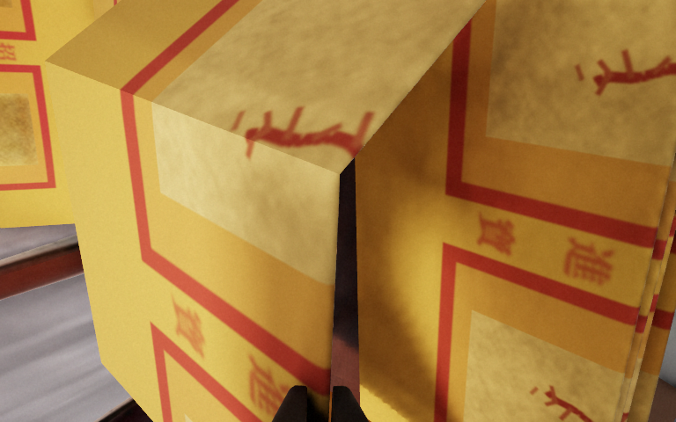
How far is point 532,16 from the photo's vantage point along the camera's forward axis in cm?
15.3

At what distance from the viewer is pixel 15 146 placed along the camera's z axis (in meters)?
0.451

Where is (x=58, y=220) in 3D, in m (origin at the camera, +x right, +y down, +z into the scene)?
(-0.280, 0.009, 0.509)

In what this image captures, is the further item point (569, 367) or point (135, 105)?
point (569, 367)

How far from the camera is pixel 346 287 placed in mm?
283

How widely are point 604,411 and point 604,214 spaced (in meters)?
0.070

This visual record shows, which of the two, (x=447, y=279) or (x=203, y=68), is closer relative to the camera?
(x=203, y=68)

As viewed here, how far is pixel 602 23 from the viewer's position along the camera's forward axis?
0.140 metres

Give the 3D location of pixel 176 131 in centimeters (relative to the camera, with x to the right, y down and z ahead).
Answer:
(-3.4, -1.7, 10.8)

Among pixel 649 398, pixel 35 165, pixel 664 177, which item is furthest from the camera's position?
pixel 35 165

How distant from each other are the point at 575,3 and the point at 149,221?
131mm

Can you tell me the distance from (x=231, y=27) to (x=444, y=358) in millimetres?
163

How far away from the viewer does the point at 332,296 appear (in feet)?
0.290

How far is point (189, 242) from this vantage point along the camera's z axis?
117 mm

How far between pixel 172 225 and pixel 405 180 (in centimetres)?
11.0

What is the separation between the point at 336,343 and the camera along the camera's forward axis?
30.5 centimetres

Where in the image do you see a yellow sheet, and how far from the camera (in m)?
(660, 337), 0.167 m

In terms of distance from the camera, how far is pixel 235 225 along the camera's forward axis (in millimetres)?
102
